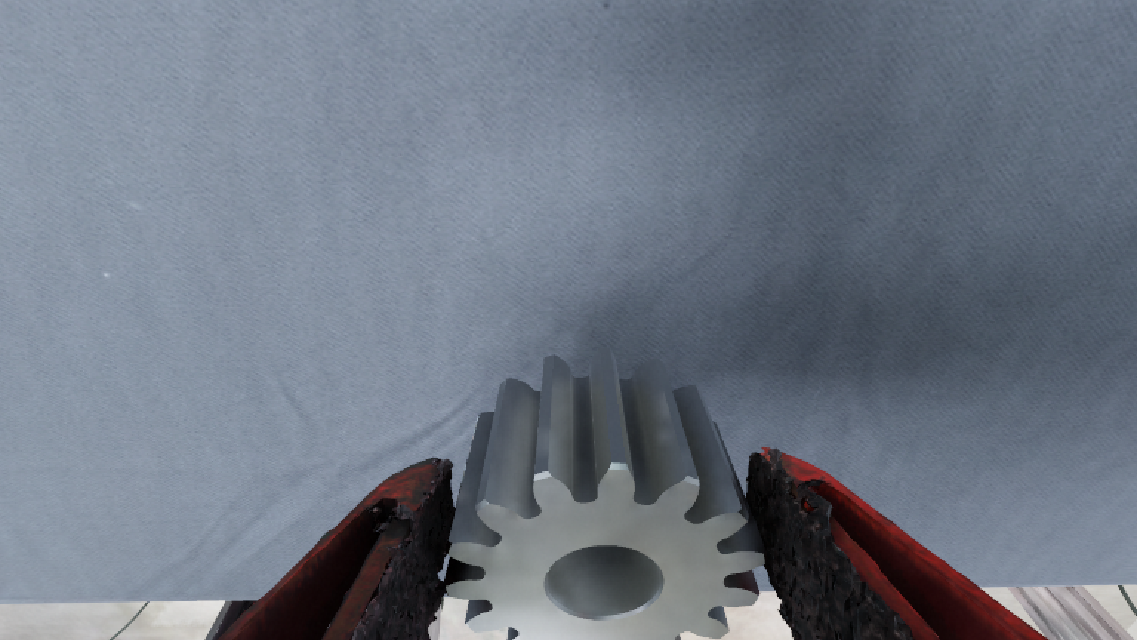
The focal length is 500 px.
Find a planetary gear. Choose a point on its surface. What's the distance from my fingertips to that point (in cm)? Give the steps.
Where the fingertips would meet: pixel (596, 511), depth ≈ 7.7 cm
Planetary gear: pixel (644, 460), depth ≈ 6.5 cm
Ahead = object depth - fingertip depth = 6.5 - 7.7 = -1.2 cm
Right of the fingertips ≈ 0.6 cm
Down from the fingertips ≈ -1.2 cm
Total distance = sqrt(ahead^2 + right^2 + down^2) = sqrt((-1.2)^2 + 0.6^2 + (-1.2)^2) = 1.8 cm
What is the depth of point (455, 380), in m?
0.141
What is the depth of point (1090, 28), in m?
0.101
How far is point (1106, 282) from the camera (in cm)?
12.8
